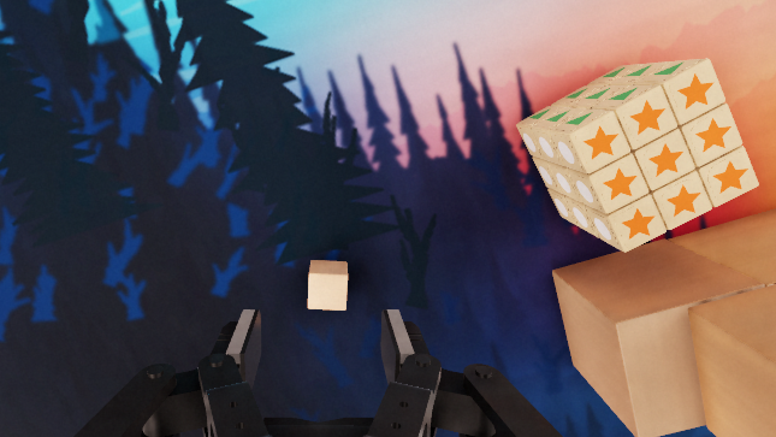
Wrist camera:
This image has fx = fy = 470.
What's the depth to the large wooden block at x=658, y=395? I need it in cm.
It's roughly 20.1 cm from the lens.
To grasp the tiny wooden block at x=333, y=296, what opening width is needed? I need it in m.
Best guess: 0.020 m.
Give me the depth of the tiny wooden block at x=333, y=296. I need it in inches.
Approximately 9.3 in.
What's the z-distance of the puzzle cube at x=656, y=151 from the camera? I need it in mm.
The puzzle cube at x=656, y=151 sits about 180 mm away.
